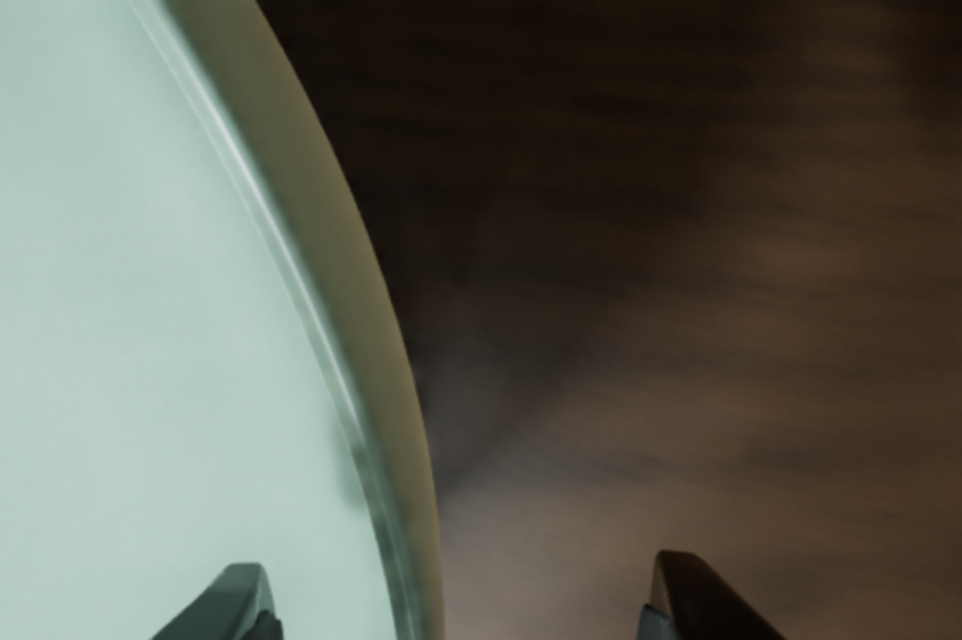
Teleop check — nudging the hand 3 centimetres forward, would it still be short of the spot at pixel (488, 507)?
yes
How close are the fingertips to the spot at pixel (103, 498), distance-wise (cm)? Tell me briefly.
I'd put it at 4.1 centimetres.
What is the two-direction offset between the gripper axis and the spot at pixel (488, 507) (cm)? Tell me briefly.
You'd move 0.4 centimetres to the right and 2.5 centimetres down.
